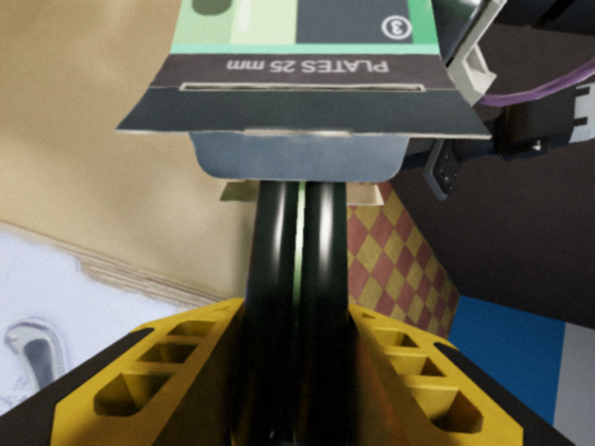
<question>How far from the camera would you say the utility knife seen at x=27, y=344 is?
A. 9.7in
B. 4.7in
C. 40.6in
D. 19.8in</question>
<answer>A</answer>
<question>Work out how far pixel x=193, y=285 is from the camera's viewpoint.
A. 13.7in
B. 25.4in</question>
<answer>A</answer>
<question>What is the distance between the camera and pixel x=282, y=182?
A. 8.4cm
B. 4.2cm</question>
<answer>A</answer>
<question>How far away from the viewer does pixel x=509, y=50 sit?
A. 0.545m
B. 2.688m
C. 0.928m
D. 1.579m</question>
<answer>C</answer>
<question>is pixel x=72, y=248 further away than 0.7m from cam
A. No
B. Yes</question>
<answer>A</answer>
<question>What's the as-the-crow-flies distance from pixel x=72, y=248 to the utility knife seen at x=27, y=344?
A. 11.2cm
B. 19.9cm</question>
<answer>A</answer>
